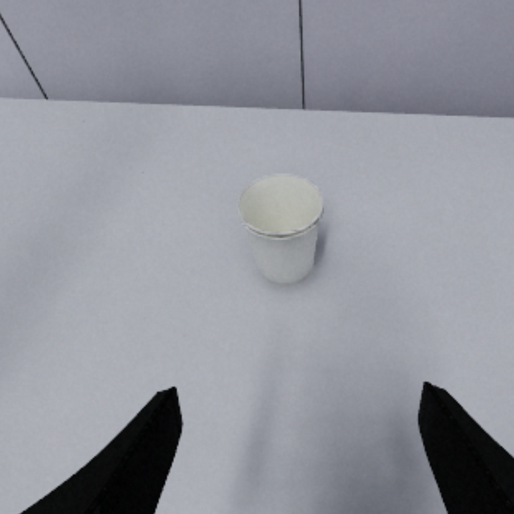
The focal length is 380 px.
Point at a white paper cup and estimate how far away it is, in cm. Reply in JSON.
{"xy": [270, 220], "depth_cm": 36.9}
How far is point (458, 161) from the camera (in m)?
0.478
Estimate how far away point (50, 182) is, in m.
0.466
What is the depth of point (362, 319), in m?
0.344
